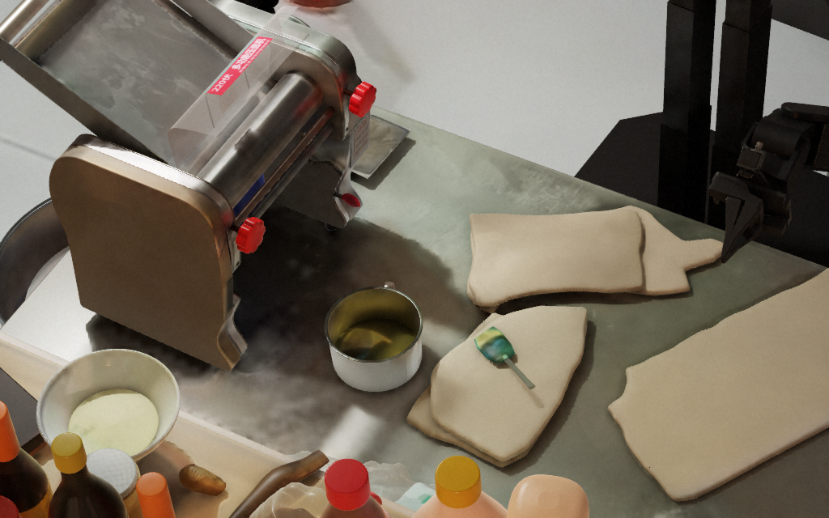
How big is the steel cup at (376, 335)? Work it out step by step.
Actual span ≈ 14.6 cm
Endpoints: (364, 287), (390, 389)
Span in the image = √((390 − 364)² + (389 − 287)²) = 105 px
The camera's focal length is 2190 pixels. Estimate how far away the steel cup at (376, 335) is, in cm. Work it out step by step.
Distance from the camera = focal length × actual span ÷ span in the image = 2190 × 14.6 ÷ 105 = 304.5 cm
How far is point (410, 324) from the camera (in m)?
3.02
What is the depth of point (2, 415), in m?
2.31
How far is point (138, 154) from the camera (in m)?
2.79
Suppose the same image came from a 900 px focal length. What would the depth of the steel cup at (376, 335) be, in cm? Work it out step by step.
Distance from the camera = focal length × actual span ÷ span in the image = 900 × 14.6 ÷ 105 = 125.1 cm
